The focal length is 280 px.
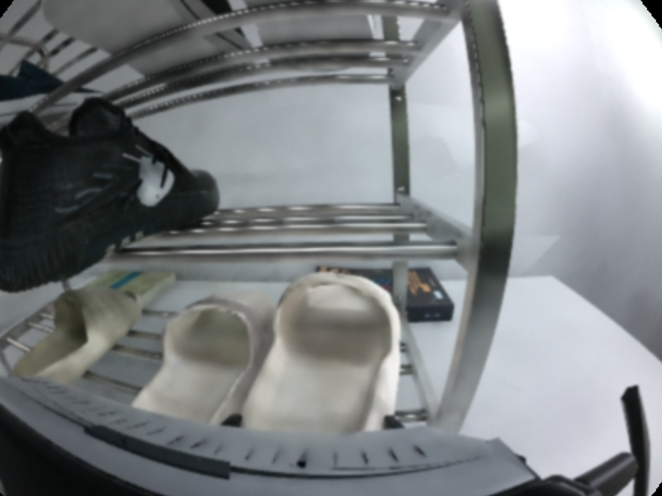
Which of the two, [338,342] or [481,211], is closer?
[481,211]

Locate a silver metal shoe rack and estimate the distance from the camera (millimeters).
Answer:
(480,26), 86 millimeters

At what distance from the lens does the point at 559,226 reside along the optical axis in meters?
0.554

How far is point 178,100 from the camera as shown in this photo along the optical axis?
0.265m

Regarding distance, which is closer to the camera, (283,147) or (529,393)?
(529,393)

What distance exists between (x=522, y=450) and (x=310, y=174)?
579 millimetres

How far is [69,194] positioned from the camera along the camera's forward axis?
0.347 ft

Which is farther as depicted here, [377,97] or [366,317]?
[377,97]

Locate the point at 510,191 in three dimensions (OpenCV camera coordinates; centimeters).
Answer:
(8.2, -2.6, 10.8)

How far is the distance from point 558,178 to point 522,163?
0.413 ft

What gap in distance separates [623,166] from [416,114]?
0.707 metres

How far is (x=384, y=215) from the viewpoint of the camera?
0.243 m

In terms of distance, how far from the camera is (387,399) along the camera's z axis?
6.21 inches

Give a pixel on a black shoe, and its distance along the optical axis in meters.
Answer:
(81, 193), 0.113 meters

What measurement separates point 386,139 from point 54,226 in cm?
55.2

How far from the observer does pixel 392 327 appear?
7.76 inches

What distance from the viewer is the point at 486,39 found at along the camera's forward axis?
0.288 ft

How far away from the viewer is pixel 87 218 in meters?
0.118

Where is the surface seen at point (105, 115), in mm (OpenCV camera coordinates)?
(-178, -107, 152)
